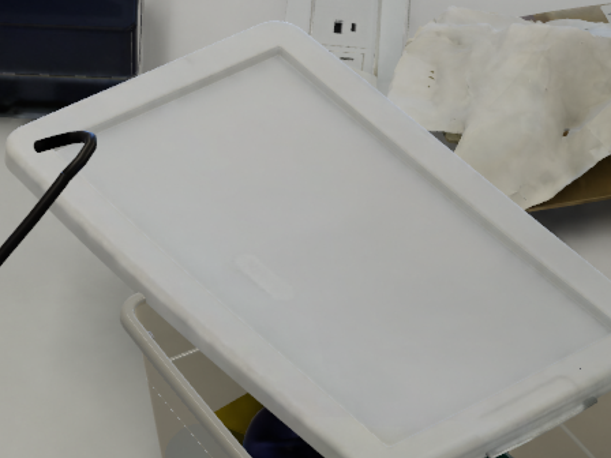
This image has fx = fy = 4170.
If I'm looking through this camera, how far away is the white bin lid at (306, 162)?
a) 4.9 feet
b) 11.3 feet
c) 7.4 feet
c) 7.4 feet
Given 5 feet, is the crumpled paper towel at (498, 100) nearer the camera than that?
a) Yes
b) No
b) No
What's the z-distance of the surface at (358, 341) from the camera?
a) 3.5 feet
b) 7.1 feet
b) 7.1 feet
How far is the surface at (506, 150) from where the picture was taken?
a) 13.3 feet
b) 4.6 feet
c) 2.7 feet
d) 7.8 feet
d) 7.8 feet
